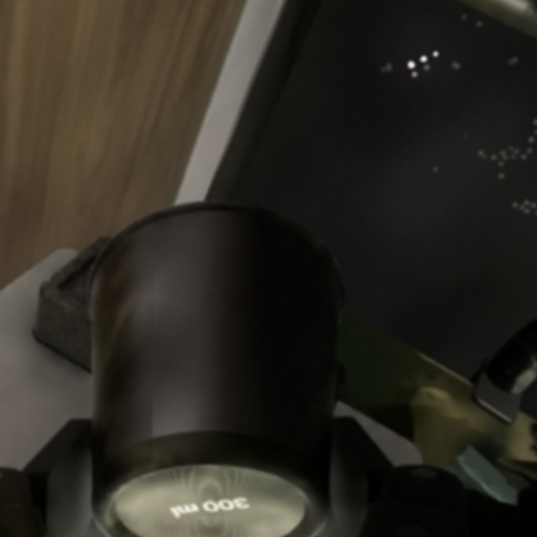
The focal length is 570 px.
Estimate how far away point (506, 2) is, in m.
0.703
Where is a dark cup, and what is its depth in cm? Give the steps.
Pixel: (175, 292)
Edges: (91, 383), (335, 383)
Size in pixels = 335 − 91 = 244 px
Real size ≈ 5.4 cm
Distance from the camera = focal length × real size ÷ size in pixels = 570 × 5.4 ÷ 244 = 12.6 cm
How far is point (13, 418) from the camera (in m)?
0.214
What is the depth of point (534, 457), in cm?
35.0
